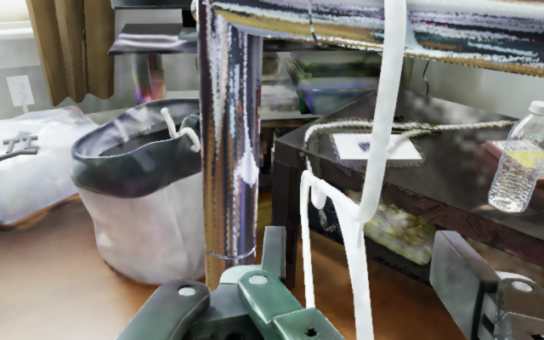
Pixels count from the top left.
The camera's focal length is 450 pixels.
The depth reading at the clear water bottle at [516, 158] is 0.744 m.
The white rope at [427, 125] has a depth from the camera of 1.102 m.
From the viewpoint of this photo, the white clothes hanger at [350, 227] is 0.191 m away.
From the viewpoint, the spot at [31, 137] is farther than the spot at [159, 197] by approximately 0.393 m.
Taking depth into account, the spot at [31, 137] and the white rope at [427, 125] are 1.219 m apart.
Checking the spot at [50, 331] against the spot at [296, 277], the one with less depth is the spot at [50, 331].
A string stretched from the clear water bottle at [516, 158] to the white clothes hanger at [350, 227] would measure 0.668 m.
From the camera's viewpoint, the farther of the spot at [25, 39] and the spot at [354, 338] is the spot at [25, 39].
